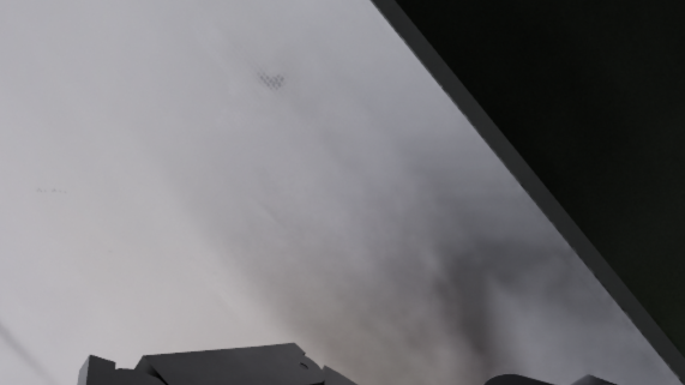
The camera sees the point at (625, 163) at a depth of 33.0 inches.
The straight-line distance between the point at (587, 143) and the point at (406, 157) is 27.6 inches.
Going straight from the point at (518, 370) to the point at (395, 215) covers 2.9 inches.
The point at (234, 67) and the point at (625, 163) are 29.2 inches apart.
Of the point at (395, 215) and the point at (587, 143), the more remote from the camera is the point at (587, 143).
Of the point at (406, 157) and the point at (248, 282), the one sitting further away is the point at (248, 282).
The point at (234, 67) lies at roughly 8.9 inches from the camera.
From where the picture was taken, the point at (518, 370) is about 9.2 inches away.
